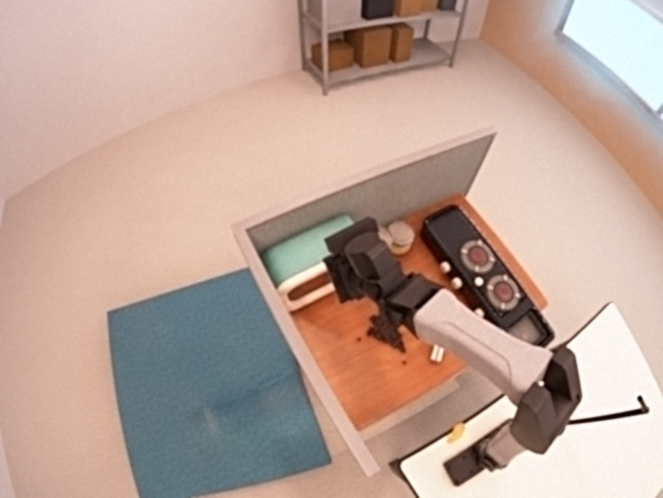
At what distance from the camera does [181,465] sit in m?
1.166

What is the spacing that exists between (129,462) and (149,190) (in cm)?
154.7

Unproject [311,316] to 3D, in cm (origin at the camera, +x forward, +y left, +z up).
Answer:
(80.2, 4.7, -15.9)

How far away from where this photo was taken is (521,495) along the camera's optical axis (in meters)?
0.569

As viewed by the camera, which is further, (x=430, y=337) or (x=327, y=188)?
(x=327, y=188)

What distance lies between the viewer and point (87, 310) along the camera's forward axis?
5.031 ft

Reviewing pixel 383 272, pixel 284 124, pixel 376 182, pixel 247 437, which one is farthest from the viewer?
pixel 284 124

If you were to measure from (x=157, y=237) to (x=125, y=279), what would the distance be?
0.298 meters

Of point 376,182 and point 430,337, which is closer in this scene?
point 430,337

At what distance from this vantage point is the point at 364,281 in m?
0.558

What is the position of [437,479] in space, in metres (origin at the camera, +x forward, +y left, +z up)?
(0.609, -0.232, -0.504)

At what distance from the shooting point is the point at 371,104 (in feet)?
7.453

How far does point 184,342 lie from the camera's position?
4.713 ft

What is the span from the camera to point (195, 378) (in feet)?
4.460

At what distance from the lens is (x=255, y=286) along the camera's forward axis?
5.163ft

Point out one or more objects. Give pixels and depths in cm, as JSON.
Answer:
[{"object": "dark toy stove", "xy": [471, 253], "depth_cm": 80.9}]

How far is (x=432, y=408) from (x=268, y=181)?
147.0 cm

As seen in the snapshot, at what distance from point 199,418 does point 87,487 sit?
0.784 meters
